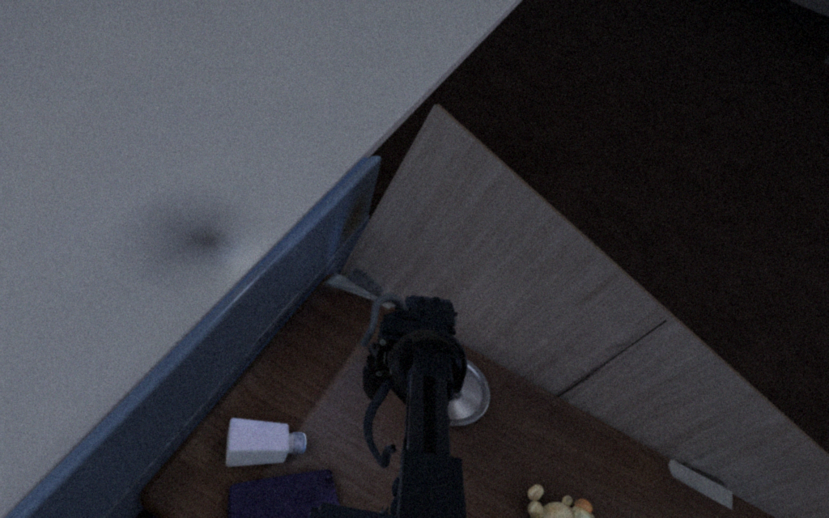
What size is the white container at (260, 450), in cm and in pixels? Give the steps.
Actual span ~ 7.6 cm
Edges: (226, 442), (305, 442)
Apparent span = 305 - 226 = 79 px
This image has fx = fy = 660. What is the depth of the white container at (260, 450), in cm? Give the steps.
Distance from the camera = focal length * actual span / apparent span = 660 * 7.6 / 79 = 63.5 cm
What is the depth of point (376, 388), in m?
0.626
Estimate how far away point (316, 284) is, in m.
0.844
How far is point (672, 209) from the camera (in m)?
2.351
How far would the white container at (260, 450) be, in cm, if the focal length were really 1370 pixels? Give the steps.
Distance from the camera = focal length * actual span / apparent span = 1370 * 7.6 / 79 = 131.8 cm
